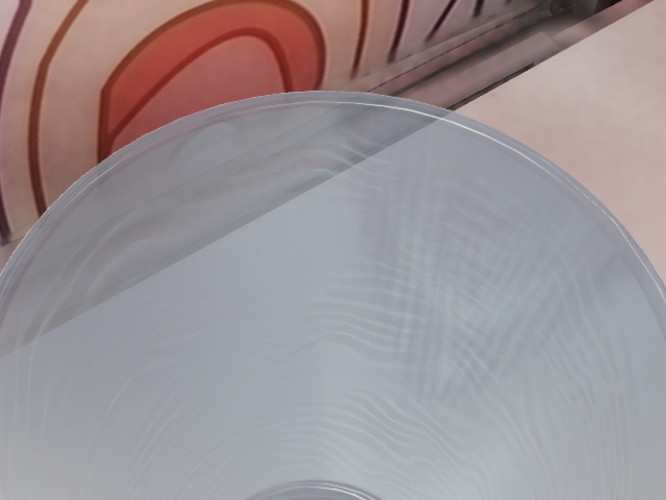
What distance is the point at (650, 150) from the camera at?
Somewhere near 30 cm.
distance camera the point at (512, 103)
Somewhere near 31 cm.
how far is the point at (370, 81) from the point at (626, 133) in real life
approx 11 cm
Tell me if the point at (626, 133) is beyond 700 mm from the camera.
no
